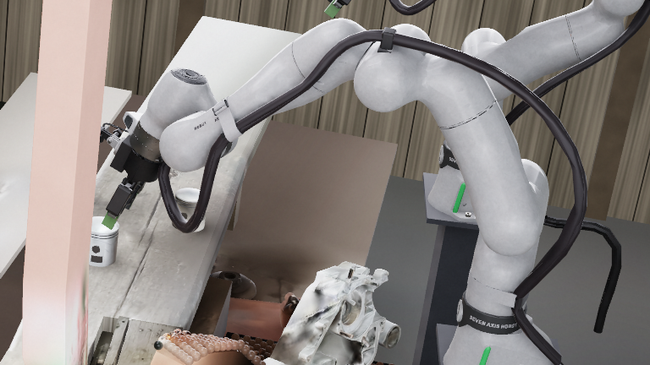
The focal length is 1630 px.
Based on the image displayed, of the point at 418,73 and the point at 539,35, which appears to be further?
the point at 539,35

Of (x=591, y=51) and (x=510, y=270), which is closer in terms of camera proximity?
(x=510, y=270)

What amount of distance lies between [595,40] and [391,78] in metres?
0.835

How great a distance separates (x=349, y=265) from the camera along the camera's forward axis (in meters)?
3.400

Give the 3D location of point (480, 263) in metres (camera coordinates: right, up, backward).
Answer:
(0.276, -0.144, -2.898)

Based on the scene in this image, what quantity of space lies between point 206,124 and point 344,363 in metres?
0.767

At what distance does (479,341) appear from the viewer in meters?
2.926

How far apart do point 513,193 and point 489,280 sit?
0.642 ft

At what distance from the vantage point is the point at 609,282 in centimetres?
365.8

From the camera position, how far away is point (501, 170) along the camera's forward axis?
2782 millimetres

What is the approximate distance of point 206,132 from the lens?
2873mm

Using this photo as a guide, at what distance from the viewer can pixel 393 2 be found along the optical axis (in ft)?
11.227

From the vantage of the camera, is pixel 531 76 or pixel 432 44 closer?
pixel 432 44

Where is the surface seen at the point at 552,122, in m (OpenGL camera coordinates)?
(0.379, 0.101, -2.719)

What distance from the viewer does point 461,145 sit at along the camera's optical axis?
9.176 ft

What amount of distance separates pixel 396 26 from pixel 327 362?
2.715 ft

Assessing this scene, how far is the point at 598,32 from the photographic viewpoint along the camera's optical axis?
340.7 centimetres
